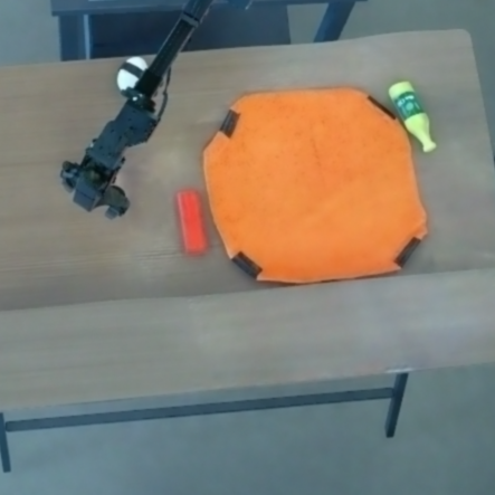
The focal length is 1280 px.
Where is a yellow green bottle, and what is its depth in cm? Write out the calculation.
Position in the image: (416, 114)
Edge pixels: (397, 83), (431, 149)
Size in the image = sqrt((431 - 397)^2 + (149 - 83)^2) = 74 px
Actual size ≈ 10.5 cm
Distance from the camera = focal length * actual size / size in the image = 1280 * 10.5 / 74 = 181.6 cm
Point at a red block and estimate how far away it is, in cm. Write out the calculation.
Position in the image: (189, 203)
Edge pixels: (187, 191), (197, 253)
Size in the image = sqrt((197 - 187)^2 + (253 - 191)^2) = 63 px
Actual size ≈ 8.9 cm
Distance from the camera = focal length * actual size / size in the image = 1280 * 8.9 / 63 = 180.8 cm
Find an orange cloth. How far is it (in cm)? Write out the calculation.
Position in the image: (300, 156)
Edge pixels: (209, 195), (414, 174)
Size in the image = sqrt((414 - 209)^2 + (195 - 174)^2) = 206 px
Actual size ≈ 29.3 cm
Distance from the camera = focal length * actual size / size in the image = 1280 * 29.3 / 206 = 182.1 cm
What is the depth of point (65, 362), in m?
1.60
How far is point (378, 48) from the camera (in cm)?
186.8
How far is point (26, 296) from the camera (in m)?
1.75
